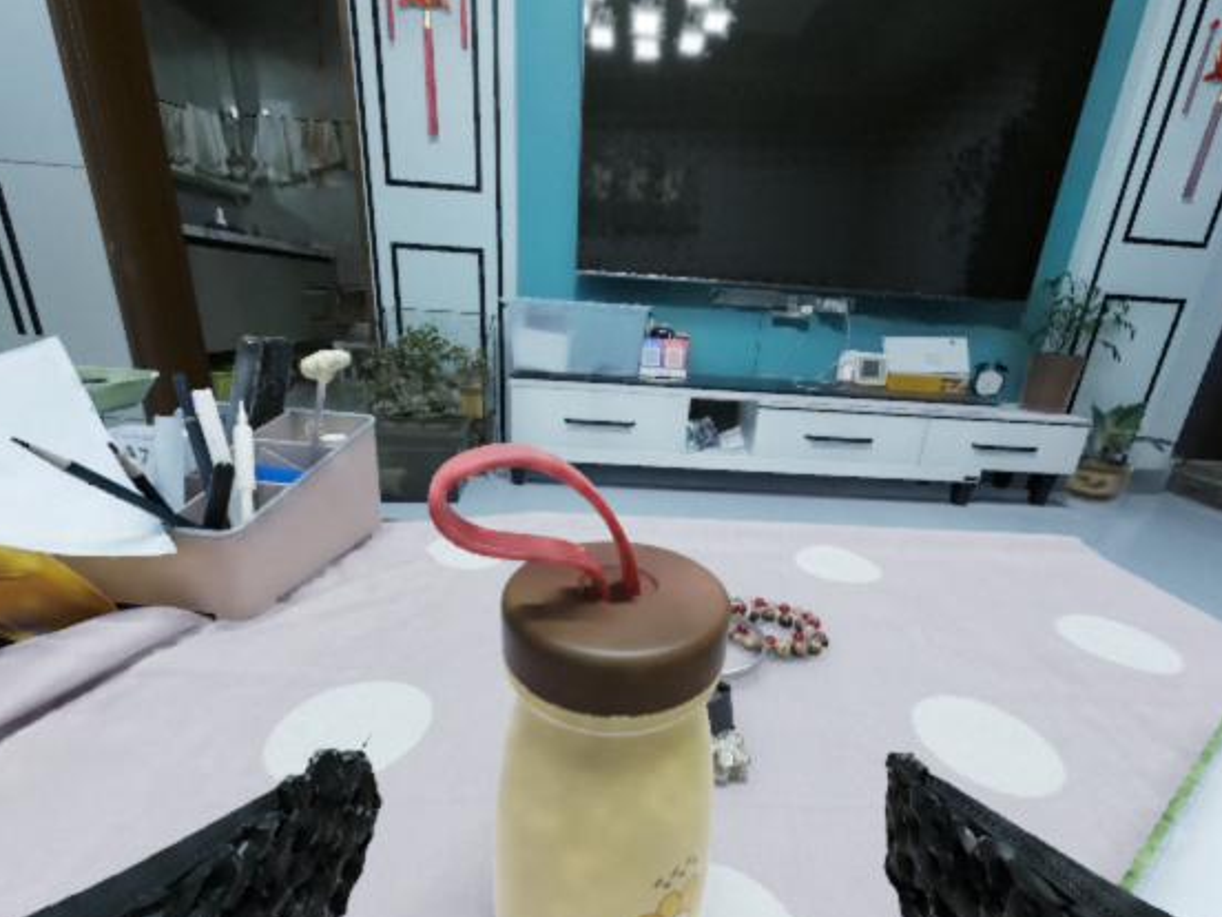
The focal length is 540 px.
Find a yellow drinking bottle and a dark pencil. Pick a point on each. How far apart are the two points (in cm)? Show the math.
Yellow drinking bottle: at (561, 836), depth ≈ 13.6 cm
Dark pencil: at (158, 512), depth ≈ 31.7 cm
Gap across the image ≈ 27.4 cm
Depth gap = 31.7 - 13.6 = 18.1 cm
Total distance = √(gap across the image² + depth gap²) = √(27.4² + 18.1²) = 32.8 cm
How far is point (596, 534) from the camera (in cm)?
50.7
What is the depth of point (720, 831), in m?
0.231
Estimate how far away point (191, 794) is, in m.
0.232
